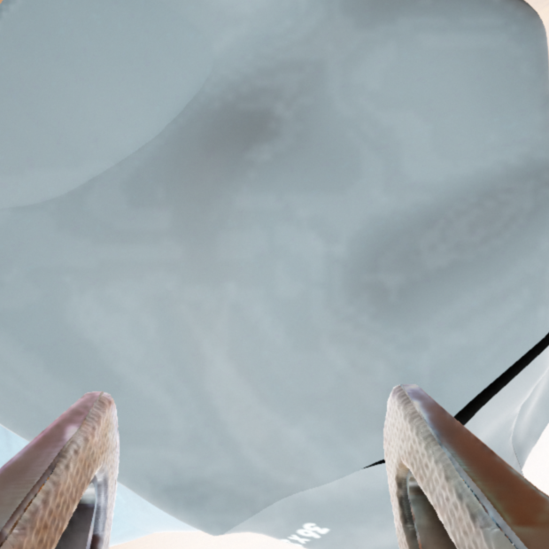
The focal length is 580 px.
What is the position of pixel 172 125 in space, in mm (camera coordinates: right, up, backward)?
(-33, 48, -186)

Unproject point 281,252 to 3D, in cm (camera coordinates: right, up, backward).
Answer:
(0.2, 0.7, -17.4)

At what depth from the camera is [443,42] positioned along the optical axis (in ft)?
0.54

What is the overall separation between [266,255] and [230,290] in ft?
0.05

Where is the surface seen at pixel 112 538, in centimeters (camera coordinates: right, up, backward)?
(-9.4, -15.2, -33.3)

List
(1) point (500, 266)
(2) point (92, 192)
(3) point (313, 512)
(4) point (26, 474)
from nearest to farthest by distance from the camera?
(4) point (26, 474) < (1) point (500, 266) < (2) point (92, 192) < (3) point (313, 512)

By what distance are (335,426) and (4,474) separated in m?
0.13

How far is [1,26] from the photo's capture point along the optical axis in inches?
6.82

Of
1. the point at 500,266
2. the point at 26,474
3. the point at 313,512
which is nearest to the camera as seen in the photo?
the point at 26,474

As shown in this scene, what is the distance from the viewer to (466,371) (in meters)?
0.17

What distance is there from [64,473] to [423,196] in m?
0.13

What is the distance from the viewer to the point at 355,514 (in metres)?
0.21

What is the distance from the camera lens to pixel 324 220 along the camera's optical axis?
0.567 ft

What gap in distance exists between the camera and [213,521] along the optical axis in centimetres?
21.8

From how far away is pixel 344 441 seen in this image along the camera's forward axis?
18.8 cm

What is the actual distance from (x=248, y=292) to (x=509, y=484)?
0.389ft

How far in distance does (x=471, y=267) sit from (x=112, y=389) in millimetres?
127

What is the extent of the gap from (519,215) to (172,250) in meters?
0.11

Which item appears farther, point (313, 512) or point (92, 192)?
point (313, 512)

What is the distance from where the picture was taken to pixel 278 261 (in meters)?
0.17

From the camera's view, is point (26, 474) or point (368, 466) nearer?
point (26, 474)

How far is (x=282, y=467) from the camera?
0.20 meters

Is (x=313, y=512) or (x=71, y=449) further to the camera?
(x=313, y=512)
